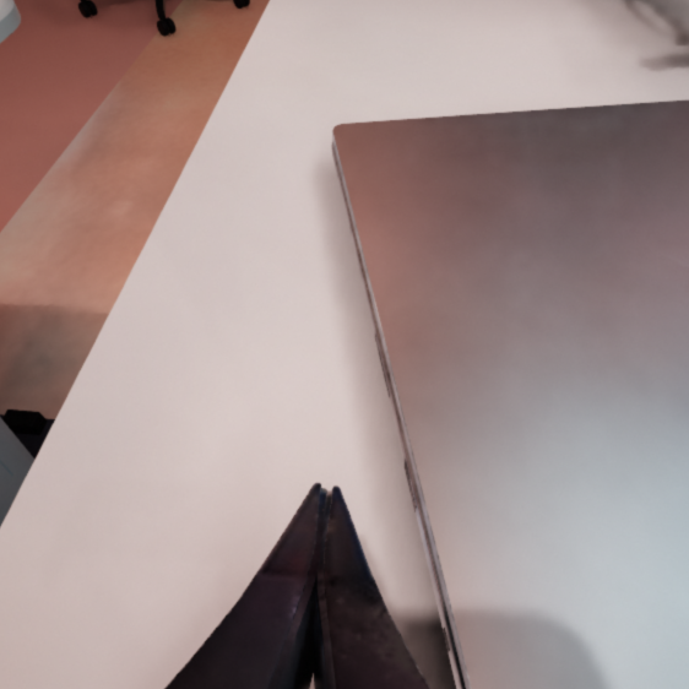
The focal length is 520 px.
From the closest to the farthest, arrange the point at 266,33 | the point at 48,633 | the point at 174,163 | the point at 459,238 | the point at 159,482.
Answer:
1. the point at 48,633
2. the point at 159,482
3. the point at 459,238
4. the point at 266,33
5. the point at 174,163

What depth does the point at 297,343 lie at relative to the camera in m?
0.190

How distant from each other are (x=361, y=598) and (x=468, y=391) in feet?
0.268

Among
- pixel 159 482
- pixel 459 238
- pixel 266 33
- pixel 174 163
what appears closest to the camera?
pixel 159 482

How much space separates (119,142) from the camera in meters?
1.565

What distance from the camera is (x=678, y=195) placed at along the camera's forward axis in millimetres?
204

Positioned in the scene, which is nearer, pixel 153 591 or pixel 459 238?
pixel 153 591

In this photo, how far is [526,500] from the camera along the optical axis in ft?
0.430

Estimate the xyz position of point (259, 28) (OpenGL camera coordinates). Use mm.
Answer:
(-58, 215, -346)

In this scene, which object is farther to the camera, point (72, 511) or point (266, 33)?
point (266, 33)

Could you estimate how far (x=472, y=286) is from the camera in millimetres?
175

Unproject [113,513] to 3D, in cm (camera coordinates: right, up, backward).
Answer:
(-6.6, -4.8, -15.4)

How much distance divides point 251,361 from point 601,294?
122 mm

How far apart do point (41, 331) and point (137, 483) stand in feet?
3.761

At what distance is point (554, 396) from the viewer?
0.488ft

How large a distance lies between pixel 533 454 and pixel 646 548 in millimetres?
33

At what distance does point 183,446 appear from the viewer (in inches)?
6.55

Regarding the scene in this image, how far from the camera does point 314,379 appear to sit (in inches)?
7.11

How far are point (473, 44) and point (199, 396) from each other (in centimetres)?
30.1

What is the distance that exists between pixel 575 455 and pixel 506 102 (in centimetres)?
23.1

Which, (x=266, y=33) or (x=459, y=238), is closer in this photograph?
(x=459, y=238)

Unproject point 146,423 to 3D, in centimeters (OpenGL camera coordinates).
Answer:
(-6.3, -2.5, -17.1)

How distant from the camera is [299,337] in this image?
191mm
